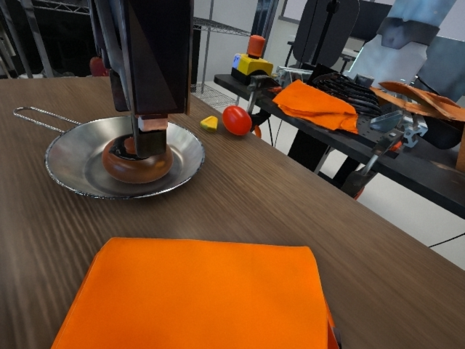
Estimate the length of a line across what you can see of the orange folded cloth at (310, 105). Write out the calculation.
Real size ≈ 16.8 cm
Edges: (281, 91), (356, 127)
Size in pixels = √((356 − 281)² + (127 − 91)²) = 83 px
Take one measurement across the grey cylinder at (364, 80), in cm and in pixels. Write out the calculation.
Real size ≈ 4.0 cm
Edges: (355, 77), (372, 83)
Size in pixels = √((372 − 355)² + (83 − 77)²) = 18 px
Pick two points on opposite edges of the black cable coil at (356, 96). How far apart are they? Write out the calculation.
Real size ≈ 15.6 cm
Edges: (321, 75), (382, 112)
Size in pixels = √((382 − 321)² + (112 − 75)²) = 71 px
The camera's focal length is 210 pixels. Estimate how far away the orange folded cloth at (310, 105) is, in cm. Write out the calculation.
Depth = focal length × real size ÷ size in pixels = 210 × 16.8 ÷ 83 = 42.5 cm
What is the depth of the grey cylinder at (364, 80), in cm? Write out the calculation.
Depth = focal length × real size ÷ size in pixels = 210 × 4.0 ÷ 18 = 46.7 cm
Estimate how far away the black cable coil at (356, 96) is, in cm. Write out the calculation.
Depth = focal length × real size ÷ size in pixels = 210 × 15.6 ÷ 71 = 46.1 cm
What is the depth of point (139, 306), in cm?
11.2
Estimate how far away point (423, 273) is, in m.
0.18
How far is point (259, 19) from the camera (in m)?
0.56
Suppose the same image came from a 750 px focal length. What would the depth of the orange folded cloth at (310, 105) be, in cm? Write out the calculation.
Depth = focal length × real size ÷ size in pixels = 750 × 16.8 ÷ 83 = 151.8 cm
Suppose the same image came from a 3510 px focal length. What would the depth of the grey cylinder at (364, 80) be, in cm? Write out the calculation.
Depth = focal length × real size ÷ size in pixels = 3510 × 4.0 ÷ 18 = 780.0 cm
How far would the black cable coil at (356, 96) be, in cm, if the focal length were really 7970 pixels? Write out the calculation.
Depth = focal length × real size ÷ size in pixels = 7970 × 15.6 ÷ 71 = 1751.2 cm
